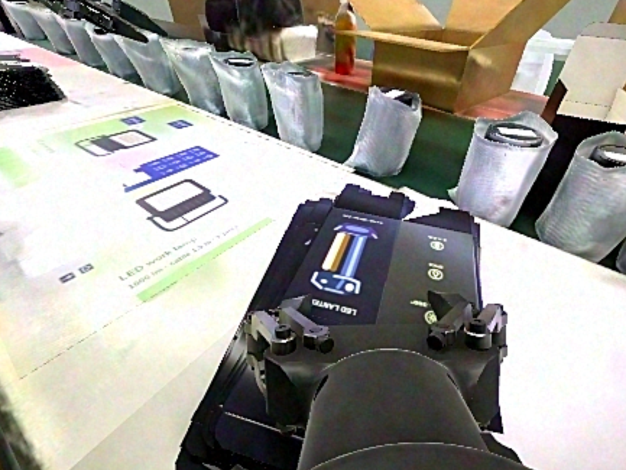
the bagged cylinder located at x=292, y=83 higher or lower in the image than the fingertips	higher
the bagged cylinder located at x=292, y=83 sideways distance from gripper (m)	left 0.110
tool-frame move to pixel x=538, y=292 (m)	right 0.171, down 0.016 and forward 0.062
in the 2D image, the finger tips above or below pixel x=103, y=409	above
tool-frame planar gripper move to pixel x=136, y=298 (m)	left 0.206 and down 0.012
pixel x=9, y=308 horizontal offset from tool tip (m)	left 0.302
